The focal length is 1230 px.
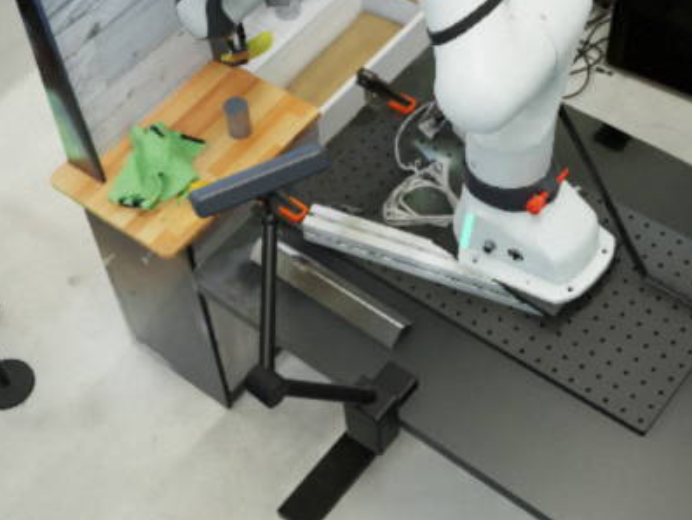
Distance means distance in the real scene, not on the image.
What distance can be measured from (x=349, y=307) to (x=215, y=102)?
627 millimetres

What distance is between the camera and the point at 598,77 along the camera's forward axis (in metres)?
2.933

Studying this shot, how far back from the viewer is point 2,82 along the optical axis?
3056 millimetres

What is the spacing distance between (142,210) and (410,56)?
2.042 feet

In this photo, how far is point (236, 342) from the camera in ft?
7.640

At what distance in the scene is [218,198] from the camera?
1.445 metres

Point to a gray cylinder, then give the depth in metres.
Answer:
[243,126], 2.089 metres

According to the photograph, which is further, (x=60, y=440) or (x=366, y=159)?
(x=60, y=440)

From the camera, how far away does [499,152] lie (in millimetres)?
1526

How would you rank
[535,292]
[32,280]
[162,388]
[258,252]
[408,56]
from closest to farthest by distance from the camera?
[535,292] < [258,252] < [408,56] < [162,388] < [32,280]

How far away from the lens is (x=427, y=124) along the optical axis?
6.216ft

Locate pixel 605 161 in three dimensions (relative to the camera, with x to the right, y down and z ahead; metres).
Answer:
(0.388, -0.147, 1.850)

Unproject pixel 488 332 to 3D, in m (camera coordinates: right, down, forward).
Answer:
(0.193, 0.098, 1.669)

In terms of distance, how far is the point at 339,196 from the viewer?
1.825 metres

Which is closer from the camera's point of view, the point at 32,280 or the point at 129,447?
the point at 129,447

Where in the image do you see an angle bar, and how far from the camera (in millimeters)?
(370,316), 1688 millimeters

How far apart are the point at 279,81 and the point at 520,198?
841 mm

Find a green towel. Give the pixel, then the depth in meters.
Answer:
[173, 157], 2.048 meters

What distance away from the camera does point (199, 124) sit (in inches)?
84.20

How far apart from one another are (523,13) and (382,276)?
18.44 inches
